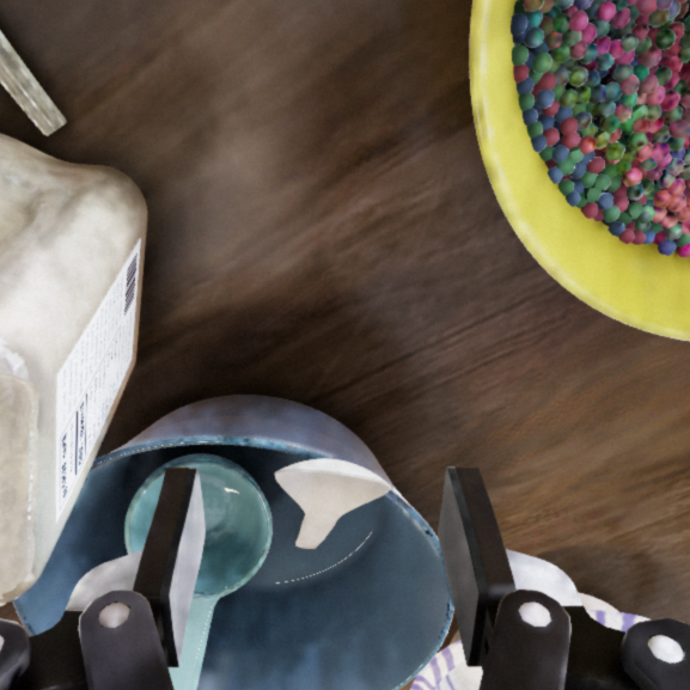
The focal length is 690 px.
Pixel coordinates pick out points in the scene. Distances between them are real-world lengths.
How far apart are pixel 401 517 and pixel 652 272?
5.61 inches

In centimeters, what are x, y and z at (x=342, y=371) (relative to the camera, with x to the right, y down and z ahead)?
(-0.1, 1.1, 28.9)

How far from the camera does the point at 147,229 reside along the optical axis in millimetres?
256

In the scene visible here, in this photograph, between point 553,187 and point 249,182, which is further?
point 249,182

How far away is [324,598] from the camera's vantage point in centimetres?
33.9

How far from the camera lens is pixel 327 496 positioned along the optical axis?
0.796 feet

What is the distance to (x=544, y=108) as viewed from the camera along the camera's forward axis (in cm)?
20.7

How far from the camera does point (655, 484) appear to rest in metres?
0.33

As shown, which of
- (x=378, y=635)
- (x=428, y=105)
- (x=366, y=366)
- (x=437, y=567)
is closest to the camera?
(x=428, y=105)

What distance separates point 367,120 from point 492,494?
18.1 centimetres

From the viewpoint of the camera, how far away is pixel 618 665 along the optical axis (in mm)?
111

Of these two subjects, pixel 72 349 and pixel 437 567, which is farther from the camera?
pixel 437 567

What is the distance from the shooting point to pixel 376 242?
26.1 centimetres

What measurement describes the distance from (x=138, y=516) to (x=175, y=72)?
0.583 feet

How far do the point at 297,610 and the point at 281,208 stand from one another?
8.01 inches

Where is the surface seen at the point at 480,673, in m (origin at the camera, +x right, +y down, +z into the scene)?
(0.079, 0.192, 0.396)

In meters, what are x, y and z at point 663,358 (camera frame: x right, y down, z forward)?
(0.130, 0.006, 0.290)

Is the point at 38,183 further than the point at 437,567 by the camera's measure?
No

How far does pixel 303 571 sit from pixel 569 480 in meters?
0.14

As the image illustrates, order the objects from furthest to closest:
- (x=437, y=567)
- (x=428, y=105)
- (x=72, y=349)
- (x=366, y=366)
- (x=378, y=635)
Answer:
(x=378, y=635), (x=366, y=366), (x=437, y=567), (x=428, y=105), (x=72, y=349)

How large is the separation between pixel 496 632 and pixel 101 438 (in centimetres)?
16.2

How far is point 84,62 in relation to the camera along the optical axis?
0.745 ft

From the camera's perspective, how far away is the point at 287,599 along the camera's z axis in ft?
1.14
